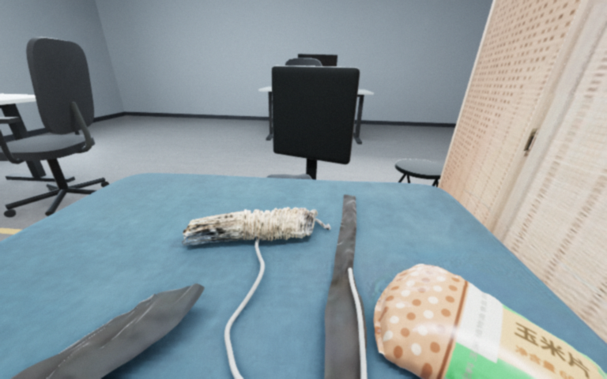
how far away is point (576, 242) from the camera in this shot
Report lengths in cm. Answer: 40.3 cm
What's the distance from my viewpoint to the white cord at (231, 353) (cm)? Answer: 21.3 cm
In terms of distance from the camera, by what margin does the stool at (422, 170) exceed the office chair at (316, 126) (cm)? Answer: 28.8 cm
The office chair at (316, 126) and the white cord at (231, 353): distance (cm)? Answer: 111.2 cm
